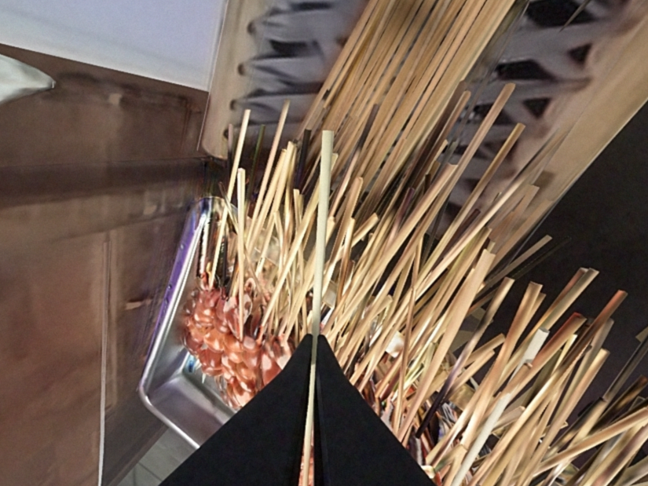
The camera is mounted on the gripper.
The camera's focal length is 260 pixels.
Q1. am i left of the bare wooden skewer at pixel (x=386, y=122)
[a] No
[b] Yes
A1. [b] Yes

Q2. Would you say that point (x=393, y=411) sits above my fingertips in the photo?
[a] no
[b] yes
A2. [a] no

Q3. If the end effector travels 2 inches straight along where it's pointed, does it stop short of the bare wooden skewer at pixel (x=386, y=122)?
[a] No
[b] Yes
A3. [b] Yes

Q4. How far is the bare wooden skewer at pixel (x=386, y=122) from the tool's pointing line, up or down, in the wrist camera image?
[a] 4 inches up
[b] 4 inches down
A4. [a] 4 inches up

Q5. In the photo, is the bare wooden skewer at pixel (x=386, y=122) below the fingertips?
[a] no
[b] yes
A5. [a] no

